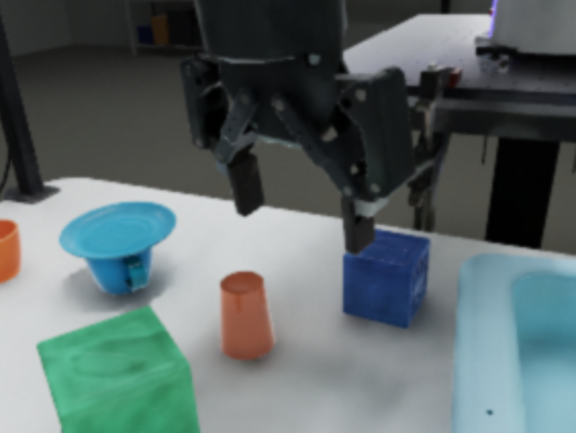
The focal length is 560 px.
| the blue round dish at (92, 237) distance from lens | 48.8 centimetres. |
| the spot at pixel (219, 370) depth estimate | 39.1 centimetres. |
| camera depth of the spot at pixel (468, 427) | 21.1 centimetres. |
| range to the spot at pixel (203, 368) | 39.4 centimetres. |
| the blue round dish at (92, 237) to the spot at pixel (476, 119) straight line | 38.0 centimetres. |
